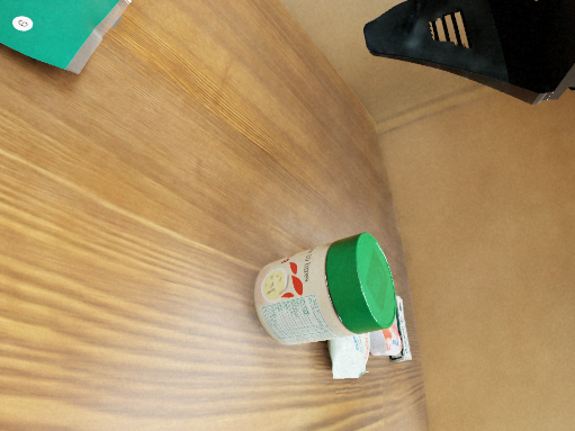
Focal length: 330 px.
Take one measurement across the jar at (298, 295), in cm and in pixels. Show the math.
Physical span: about 6.1 cm
Edge pixels: (289, 256), (309, 341)
Span in pixels = sqrt((309 - 289)^2 + (341 - 256)^2) = 87 px
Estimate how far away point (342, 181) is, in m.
0.459
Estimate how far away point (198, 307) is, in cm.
18.6
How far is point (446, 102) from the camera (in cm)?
70.4
